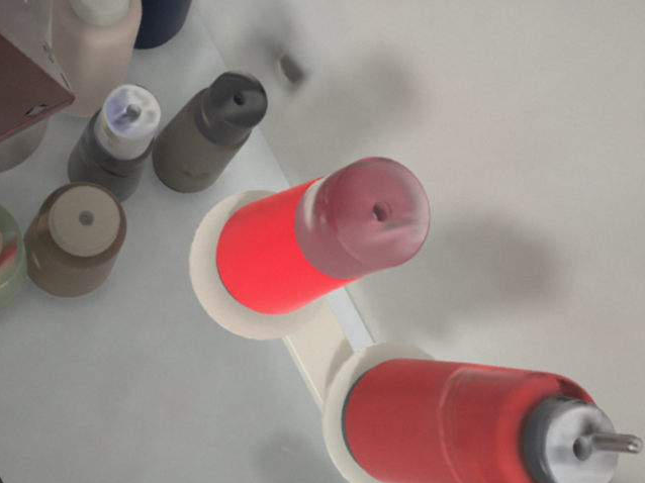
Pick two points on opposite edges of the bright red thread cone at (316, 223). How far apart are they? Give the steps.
Physical size ~ 4.1 cm
Endpoints: (300, 185), (344, 285)
Apparent size = sqrt((344 - 300)**2 + (285 - 185)**2) = 109 px
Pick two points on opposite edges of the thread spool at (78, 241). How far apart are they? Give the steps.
Physical size ~ 4.6 cm
Endpoints: (33, 219), (116, 260)
Apparent size = sqrt((116 - 33)**2 + (260 - 219)**2) = 93 px
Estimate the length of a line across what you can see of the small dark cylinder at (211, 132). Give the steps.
Physical size ~ 3.9 cm
Endpoints: (182, 108), (236, 154)
Apparent size = sqrt((236 - 182)**2 + (154 - 108)**2) = 71 px
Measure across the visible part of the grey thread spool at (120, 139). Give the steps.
Physical size ~ 3.7 cm
Endpoints: (86, 126), (151, 152)
Apparent size = sqrt((151 - 86)**2 + (152 - 126)**2) = 70 px
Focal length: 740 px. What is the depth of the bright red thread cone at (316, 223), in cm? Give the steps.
Depth = focal length * physical size / apparent size = 740 * 4.1 / 109 = 27.8 cm
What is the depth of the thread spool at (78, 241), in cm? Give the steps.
Depth = focal length * physical size / apparent size = 740 * 4.6 / 93 = 36.6 cm
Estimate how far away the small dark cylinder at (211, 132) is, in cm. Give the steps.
Depth = focal length * physical size / apparent size = 740 * 3.9 / 71 = 40.6 cm
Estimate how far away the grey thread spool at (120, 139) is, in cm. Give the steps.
Depth = focal length * physical size / apparent size = 740 * 3.7 / 70 = 39.1 cm
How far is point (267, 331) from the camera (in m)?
0.346
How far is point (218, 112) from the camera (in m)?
0.373
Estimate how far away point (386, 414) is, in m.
0.295
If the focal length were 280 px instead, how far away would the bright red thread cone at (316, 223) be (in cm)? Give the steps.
Depth = focal length * physical size / apparent size = 280 * 4.1 / 109 = 10.5 cm
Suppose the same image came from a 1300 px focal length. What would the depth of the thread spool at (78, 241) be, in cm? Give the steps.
Depth = focal length * physical size / apparent size = 1300 * 4.6 / 93 = 64.3 cm
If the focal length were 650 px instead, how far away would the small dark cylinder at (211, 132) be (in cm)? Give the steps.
Depth = focal length * physical size / apparent size = 650 * 3.9 / 71 = 35.7 cm
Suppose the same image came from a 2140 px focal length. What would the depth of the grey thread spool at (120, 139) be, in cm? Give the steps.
Depth = focal length * physical size / apparent size = 2140 * 3.7 / 70 = 113.1 cm
